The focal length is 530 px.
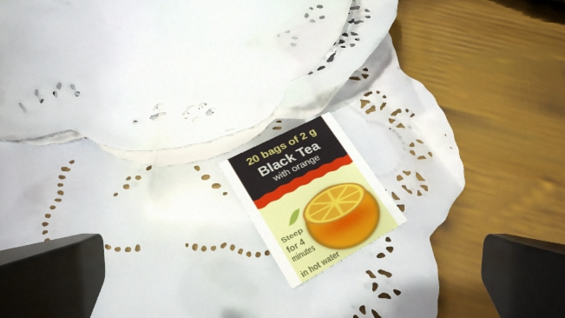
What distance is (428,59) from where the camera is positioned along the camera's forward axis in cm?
26.2

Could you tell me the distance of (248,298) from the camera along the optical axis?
0.195 m

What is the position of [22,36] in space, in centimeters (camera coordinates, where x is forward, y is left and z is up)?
(25.1, 12.5, 5.9)

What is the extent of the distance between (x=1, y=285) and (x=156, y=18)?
0.685 feet

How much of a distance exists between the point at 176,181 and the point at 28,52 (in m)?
0.100

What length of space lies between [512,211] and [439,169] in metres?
0.034

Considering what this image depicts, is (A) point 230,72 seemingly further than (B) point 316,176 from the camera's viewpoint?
Yes

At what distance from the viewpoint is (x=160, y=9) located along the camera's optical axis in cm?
26.7

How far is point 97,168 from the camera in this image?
221 mm

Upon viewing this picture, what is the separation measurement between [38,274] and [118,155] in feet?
0.469

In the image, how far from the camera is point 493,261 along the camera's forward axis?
0.358 feet

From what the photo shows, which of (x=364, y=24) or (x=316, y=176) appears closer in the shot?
(x=316, y=176)

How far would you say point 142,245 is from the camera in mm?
204

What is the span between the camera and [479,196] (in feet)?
0.733

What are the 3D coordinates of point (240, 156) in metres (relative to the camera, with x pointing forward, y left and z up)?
(0.225, 0.018, 0.001)

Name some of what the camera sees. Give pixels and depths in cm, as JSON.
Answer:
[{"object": "tea bag packet", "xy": [313, 175], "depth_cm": 21.9}, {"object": "white paper doily", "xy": [239, 314], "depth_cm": 19.2}]

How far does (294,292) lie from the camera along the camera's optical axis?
19.6cm

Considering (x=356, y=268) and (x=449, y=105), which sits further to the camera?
(x=449, y=105)
